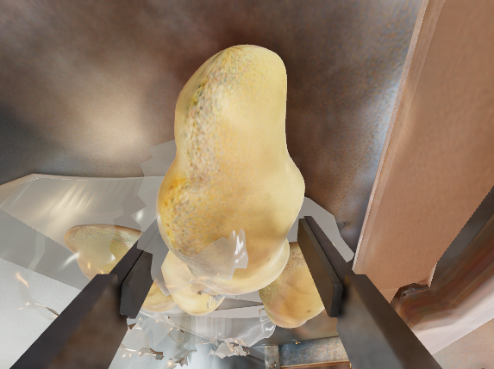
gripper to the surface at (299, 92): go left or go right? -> Right.
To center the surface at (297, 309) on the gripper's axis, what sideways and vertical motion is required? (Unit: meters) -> 0.052m right, then 0.106m down.
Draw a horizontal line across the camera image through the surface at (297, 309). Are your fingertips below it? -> No.
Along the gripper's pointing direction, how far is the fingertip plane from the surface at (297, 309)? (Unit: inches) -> 1.5in.
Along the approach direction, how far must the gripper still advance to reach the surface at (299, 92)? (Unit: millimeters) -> 11mm.
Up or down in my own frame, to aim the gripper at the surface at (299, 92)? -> Up.
